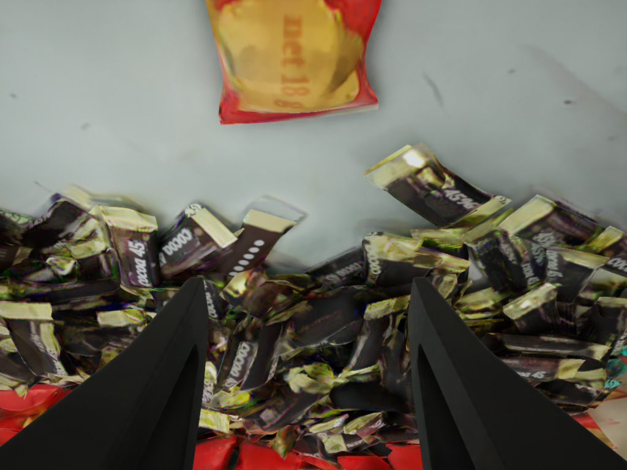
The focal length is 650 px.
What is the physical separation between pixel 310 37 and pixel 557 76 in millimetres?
92

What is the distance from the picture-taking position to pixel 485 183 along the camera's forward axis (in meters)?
0.279

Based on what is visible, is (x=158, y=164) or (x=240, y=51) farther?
(x=158, y=164)

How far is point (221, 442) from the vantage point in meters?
0.517

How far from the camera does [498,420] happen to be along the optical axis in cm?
9.3

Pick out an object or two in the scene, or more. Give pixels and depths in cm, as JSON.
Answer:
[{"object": "dark chocolate bar", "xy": [131, 243], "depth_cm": 30.8}]

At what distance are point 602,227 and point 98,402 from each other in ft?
0.843

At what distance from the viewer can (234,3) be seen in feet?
0.652

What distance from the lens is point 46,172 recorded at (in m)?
0.289

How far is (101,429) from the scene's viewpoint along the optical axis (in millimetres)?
91

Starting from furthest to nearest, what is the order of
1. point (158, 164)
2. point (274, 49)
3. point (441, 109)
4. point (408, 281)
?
point (408, 281)
point (158, 164)
point (441, 109)
point (274, 49)

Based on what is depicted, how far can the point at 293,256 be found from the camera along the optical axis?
0.335 meters

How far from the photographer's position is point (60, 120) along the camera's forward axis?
0.854 ft

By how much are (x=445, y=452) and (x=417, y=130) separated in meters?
0.151

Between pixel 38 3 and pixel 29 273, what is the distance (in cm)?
15.8

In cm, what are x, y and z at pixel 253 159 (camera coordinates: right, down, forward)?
(-2.5, -3.2, 27.4)

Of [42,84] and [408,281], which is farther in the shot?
[408,281]

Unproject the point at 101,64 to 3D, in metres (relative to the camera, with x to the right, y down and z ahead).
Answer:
(-0.076, -0.061, 0.235)
